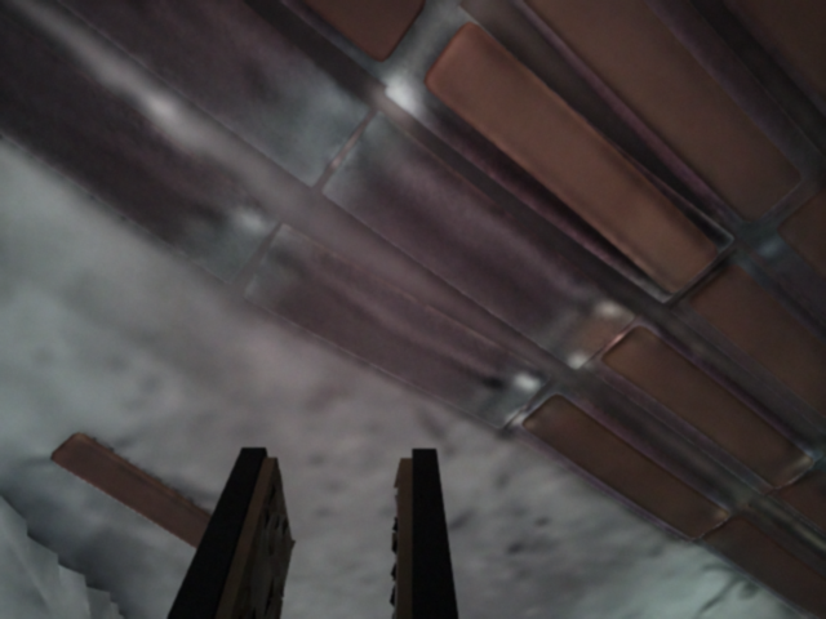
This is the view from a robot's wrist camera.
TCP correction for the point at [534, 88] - Right 3.2 cm / up 6.6 cm
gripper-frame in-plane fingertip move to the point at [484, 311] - Right 2.7 cm / up 2.2 cm
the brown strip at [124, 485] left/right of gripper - Left
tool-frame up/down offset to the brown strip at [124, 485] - Down 2.6 cm
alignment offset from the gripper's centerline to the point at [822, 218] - Right 8.9 cm / up 4.3 cm
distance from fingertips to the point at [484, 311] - 4.7 cm
